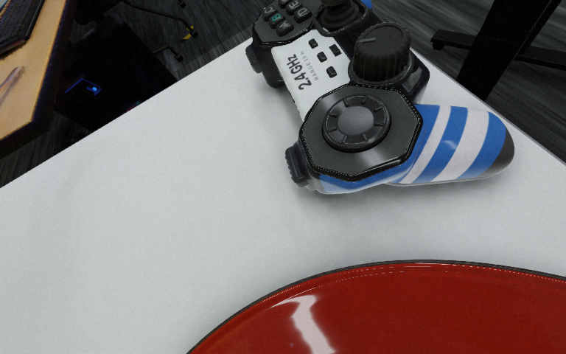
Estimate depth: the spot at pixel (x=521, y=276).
It's 6.6 cm away.
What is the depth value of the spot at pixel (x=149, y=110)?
Close to 20.3 cm.
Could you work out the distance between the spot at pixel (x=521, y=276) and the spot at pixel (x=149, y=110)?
They're about 25.3 cm apart.
